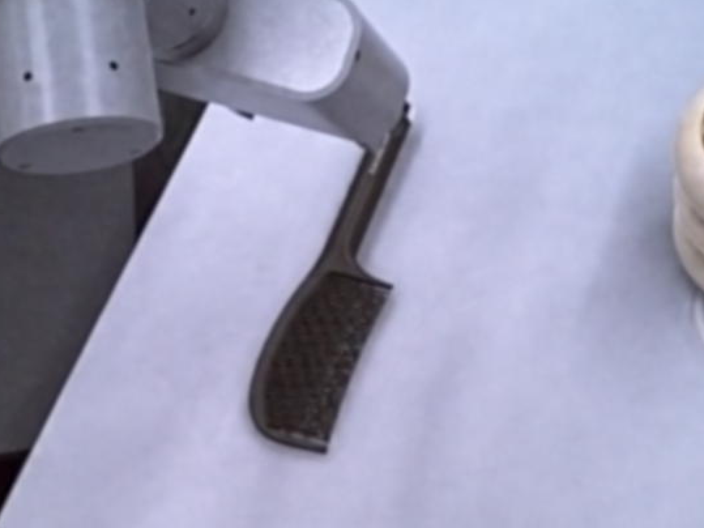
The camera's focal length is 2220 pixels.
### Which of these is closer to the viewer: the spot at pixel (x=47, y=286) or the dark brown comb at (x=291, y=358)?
the dark brown comb at (x=291, y=358)

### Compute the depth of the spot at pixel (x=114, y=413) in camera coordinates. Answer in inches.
about 45.9 inches

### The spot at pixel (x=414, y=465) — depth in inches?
about 44.5 inches

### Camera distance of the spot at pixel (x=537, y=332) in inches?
about 45.9 inches

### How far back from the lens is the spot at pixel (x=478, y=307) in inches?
about 46.4 inches

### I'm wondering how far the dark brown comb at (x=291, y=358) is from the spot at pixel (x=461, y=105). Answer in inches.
about 7.5 inches

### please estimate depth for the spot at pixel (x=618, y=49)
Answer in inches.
about 49.8 inches

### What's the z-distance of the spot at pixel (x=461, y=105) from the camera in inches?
about 49.4 inches

